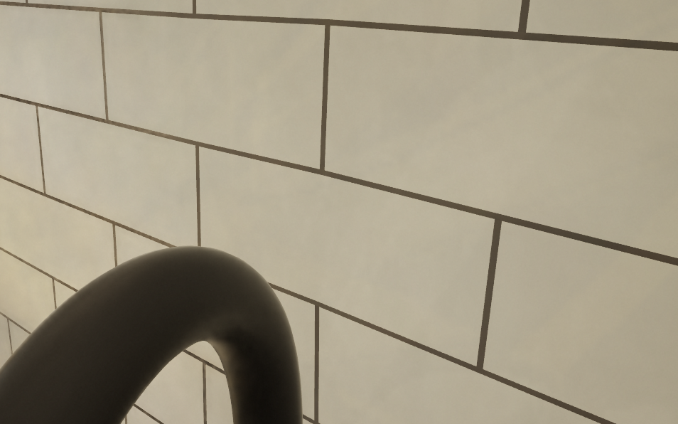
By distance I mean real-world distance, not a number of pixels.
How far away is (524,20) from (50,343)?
0.328 ft

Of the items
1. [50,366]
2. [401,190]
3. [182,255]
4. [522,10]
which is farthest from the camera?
[401,190]

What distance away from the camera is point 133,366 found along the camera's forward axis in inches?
3.39

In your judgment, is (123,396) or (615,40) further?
(615,40)

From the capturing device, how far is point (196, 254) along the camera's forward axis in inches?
4.23

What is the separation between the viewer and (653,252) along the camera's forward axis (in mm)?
119

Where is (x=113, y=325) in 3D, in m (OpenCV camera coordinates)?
(-0.030, 0.015, 0.086)

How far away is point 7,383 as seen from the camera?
0.256 ft

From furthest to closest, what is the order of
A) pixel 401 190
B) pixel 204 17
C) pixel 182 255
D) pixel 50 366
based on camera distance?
pixel 204 17 > pixel 401 190 > pixel 182 255 > pixel 50 366

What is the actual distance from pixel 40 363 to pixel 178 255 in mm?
29

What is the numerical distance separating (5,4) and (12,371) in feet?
0.727

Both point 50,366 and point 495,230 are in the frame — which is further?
point 495,230

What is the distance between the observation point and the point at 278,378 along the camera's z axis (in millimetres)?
141

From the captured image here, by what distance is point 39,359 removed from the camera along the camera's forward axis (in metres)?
0.080

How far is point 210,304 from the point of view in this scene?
0.103m

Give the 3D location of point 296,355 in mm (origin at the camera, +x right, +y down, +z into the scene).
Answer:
(-10, 32, 146)

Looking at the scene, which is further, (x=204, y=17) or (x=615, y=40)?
(x=204, y=17)

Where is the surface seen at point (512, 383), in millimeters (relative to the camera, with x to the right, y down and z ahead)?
(39, 38, 144)

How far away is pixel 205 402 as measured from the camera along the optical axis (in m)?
0.224

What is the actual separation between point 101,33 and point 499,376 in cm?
16.6

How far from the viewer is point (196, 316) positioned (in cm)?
10.0

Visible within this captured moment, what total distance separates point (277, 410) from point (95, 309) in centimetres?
7.0
